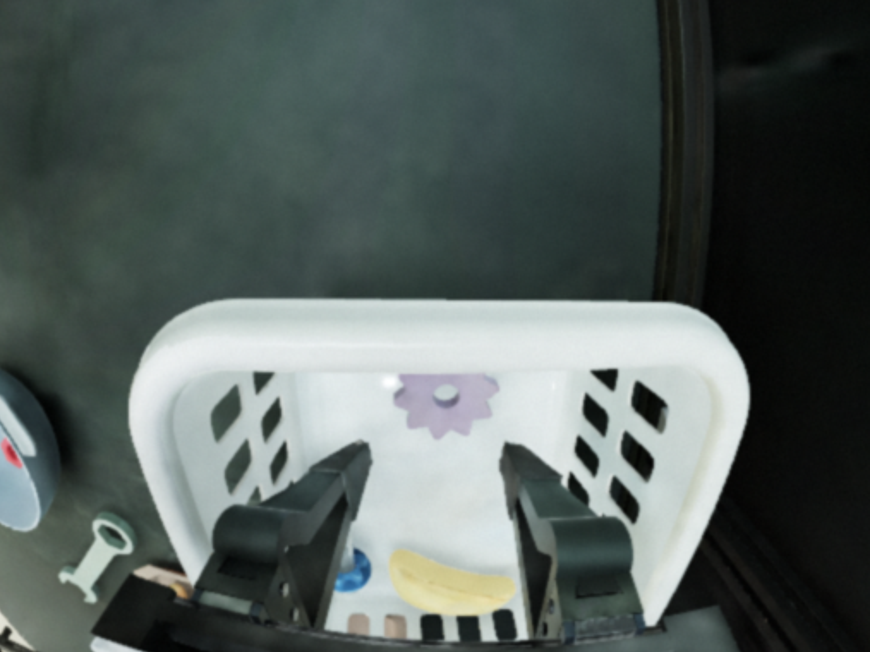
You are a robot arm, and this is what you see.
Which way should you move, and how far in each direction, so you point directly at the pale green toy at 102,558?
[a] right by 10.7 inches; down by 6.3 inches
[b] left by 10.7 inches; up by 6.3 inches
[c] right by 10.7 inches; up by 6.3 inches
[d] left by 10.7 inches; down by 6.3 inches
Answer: d
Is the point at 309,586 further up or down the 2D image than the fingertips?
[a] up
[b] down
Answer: b
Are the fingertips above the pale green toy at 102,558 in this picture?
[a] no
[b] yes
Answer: b
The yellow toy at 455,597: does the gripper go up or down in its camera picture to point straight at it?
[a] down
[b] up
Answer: a
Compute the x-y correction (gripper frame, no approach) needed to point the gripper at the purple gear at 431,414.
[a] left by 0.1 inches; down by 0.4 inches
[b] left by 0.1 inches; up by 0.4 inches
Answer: a
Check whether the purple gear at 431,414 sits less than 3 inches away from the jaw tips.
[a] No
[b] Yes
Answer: b
